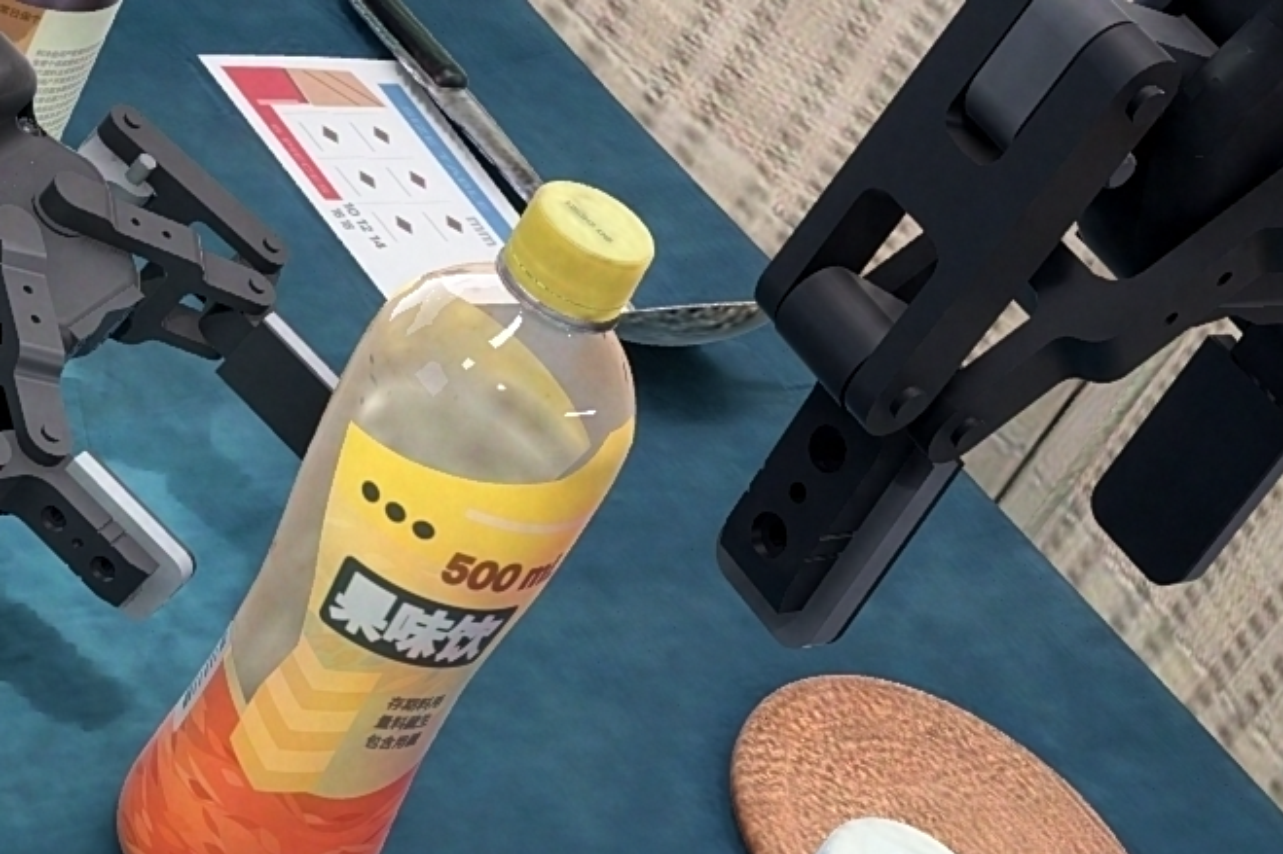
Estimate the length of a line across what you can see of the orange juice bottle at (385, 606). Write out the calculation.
Actual span ≈ 5.8 cm
Edges: (272, 540), (480, 663)
Span in the image = √((480 − 272)² + (663 − 540)²) = 242 px
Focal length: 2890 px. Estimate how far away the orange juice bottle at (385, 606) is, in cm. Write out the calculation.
Distance from the camera = focal length × actual span ÷ span in the image = 2890 × 5.8 ÷ 242 = 69.3 cm
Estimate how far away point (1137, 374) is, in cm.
131.7
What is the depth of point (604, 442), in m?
0.661
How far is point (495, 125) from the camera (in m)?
1.116
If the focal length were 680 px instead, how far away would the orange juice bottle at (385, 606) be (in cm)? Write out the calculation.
Distance from the camera = focal length × actual span ÷ span in the image = 680 × 5.8 ÷ 242 = 16.3 cm
